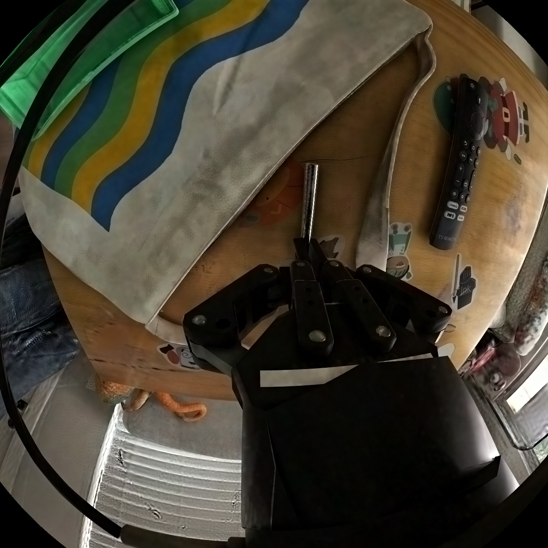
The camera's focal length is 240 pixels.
How much farther off is the orange octopus at (118, 396) than the spot at (48, 193)?
58.4 cm
Compare the spot at (213, 133) with the spot at (110, 312): which one is closer to the camera?
The spot at (213, 133)
The spoon at (306, 222): more than 21 cm from the lens or not? (Y/N)
N
Which is the more faraway one, the spot at (105, 339) or the spot at (292, 156)?
The spot at (105, 339)
What distance separates the black remote control at (470, 147) from the camera?
12.3 cm
